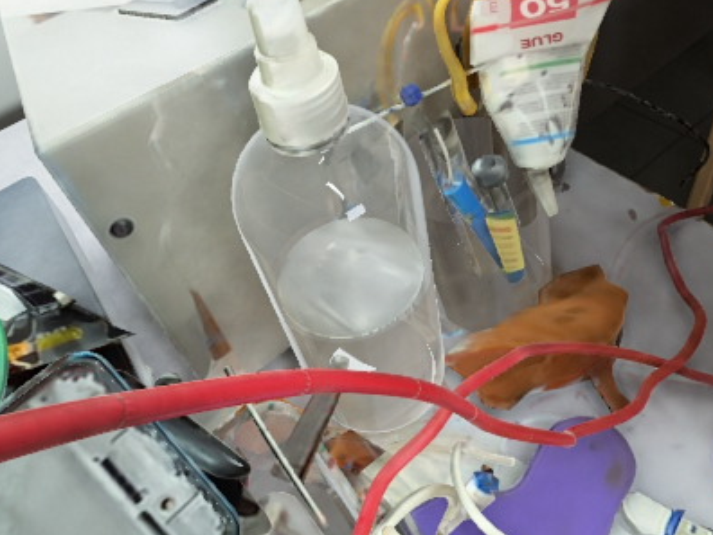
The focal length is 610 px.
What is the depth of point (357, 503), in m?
0.192
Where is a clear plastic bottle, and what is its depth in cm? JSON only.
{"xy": [377, 285], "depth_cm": 20.6}
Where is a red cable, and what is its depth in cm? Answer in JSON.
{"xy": [63, 424], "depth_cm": 6.5}
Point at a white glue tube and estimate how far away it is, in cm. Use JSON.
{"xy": [537, 87], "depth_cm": 24.7}
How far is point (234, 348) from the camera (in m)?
0.297
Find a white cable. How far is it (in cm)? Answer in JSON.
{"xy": [458, 510], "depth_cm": 19.5}
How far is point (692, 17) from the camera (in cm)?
149.1
